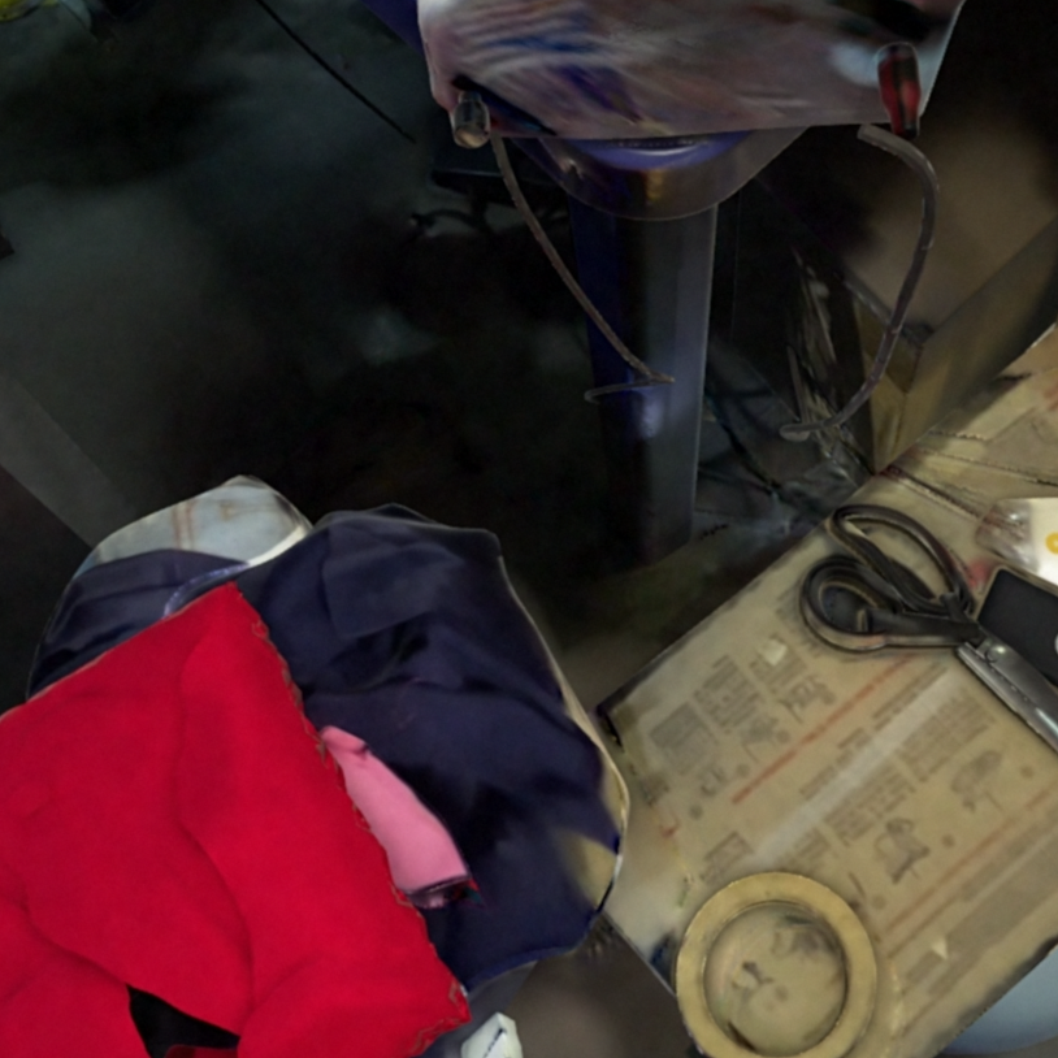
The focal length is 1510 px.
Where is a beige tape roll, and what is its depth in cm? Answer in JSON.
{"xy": [731, 900], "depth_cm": 80.5}
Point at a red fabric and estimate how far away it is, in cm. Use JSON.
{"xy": [229, 913], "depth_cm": 66.0}
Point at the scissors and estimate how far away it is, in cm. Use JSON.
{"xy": [1049, 715], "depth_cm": 83.7}
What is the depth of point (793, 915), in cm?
81.5
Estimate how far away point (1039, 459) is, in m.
0.90
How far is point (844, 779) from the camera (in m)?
0.84
